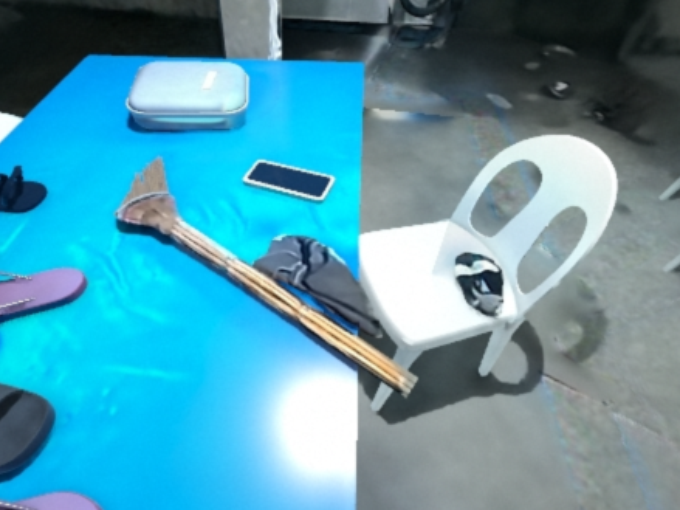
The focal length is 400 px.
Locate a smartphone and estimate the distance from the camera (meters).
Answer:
[284,177], 0.816 meters

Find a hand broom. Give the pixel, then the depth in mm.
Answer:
(152, 216), 683 mm

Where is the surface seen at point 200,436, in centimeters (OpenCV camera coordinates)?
(-17.8, 23.1, 48.5)

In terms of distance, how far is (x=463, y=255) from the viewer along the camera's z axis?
1169mm

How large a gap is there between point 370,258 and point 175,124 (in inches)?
24.89

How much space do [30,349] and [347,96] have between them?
91.3cm

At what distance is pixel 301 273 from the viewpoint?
646 millimetres

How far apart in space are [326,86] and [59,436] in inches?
39.38

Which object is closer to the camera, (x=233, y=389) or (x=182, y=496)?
(x=182, y=496)

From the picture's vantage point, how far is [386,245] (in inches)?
47.97

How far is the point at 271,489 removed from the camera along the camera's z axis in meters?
0.46

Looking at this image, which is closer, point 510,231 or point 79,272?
point 79,272

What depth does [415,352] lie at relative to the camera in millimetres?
1030

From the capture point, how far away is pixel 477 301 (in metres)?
1.07

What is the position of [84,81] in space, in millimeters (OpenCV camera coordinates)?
(-696, -473, 1021)

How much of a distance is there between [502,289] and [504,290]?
0.156 feet

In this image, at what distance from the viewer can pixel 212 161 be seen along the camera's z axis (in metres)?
0.85

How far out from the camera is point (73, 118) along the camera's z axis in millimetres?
905

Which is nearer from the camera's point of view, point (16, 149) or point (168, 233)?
point (168, 233)

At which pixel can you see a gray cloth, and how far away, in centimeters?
(338, 287), 63.6 centimeters

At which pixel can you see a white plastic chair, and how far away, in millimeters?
(411,276), 1154 millimeters

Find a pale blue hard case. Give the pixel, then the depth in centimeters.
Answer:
(217, 99), 87.8 centimeters
